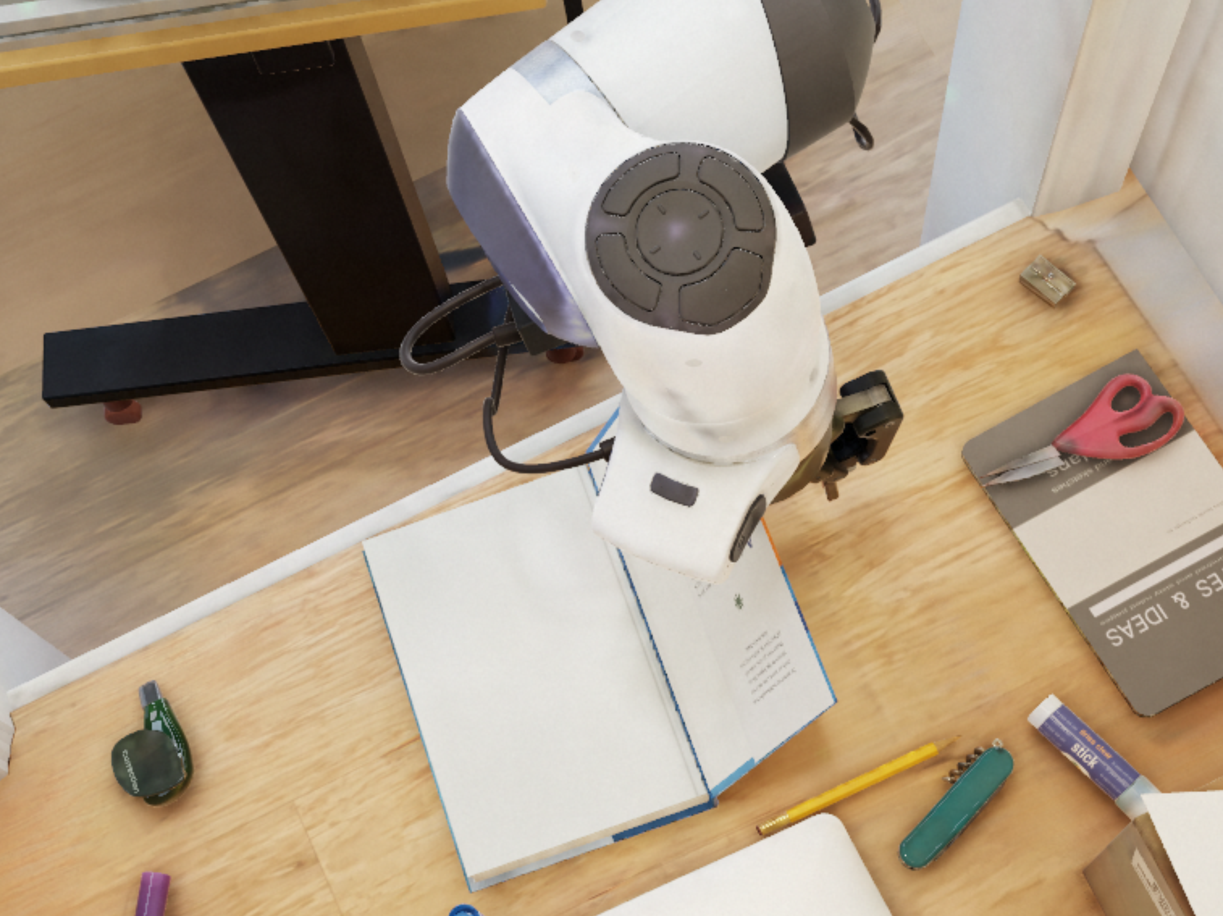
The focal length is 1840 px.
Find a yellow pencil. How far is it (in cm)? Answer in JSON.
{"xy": [832, 795], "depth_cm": 110.5}
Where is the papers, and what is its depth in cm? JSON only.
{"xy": [1220, 861], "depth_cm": 89.4}
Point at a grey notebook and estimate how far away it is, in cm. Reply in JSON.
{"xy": [1162, 614], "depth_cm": 111.4}
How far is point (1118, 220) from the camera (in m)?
1.209
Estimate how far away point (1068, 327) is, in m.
1.189
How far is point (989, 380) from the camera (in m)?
1.185
